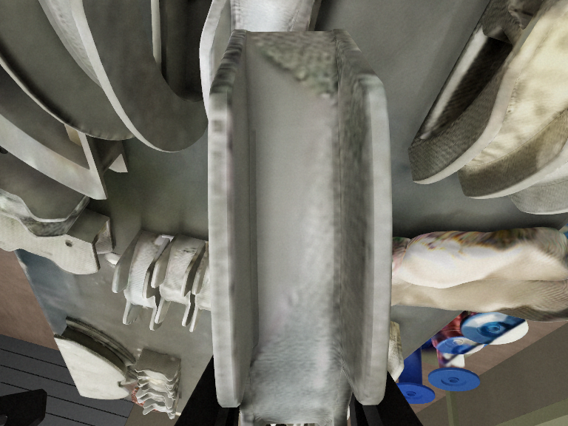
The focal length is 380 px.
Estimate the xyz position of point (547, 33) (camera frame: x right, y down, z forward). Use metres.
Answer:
(0.091, -0.062, 0.130)

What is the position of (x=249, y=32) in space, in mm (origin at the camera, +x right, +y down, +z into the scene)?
(-9, -47, 98)

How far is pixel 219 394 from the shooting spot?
0.066m

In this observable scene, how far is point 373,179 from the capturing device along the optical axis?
6.2 centimetres

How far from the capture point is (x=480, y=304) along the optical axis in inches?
10.86

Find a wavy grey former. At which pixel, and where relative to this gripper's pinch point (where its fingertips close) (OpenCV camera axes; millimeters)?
[165, 398], offset (-189, 254, 482)

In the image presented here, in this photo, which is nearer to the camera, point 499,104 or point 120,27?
point 120,27

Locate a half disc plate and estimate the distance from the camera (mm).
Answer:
[92, 369], 550 mm

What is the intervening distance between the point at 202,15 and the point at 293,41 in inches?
5.10

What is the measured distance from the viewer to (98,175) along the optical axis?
0.255 metres

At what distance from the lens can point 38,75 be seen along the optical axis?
12.9 centimetres

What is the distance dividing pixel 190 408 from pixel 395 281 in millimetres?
220

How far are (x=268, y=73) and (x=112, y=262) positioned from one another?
1.180 feet

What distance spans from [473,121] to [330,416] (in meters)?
0.125

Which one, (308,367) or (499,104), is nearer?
(308,367)

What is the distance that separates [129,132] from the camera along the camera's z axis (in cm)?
21.1

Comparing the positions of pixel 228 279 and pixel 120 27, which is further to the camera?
pixel 120 27

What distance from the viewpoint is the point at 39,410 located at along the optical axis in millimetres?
159

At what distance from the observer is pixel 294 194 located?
8.2 cm
